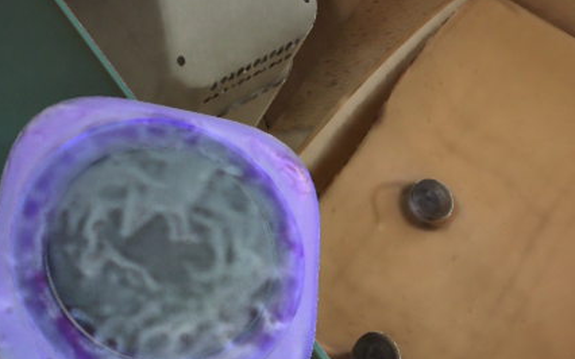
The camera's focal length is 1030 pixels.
Question: Distance from camera: which is greater, the dark gray disc at pixel <436, 200> or point <207, 280>?
Answer: The dark gray disc at pixel <436, 200>

Question: Next, the distance between the dark gray disc at pixel <436, 200> and point <543, 154>. No need to be exact.
Answer: Roughly 7 in

Question: i need the depth for point <525, 254>
No need to be exact.
Answer: Roughly 43 in

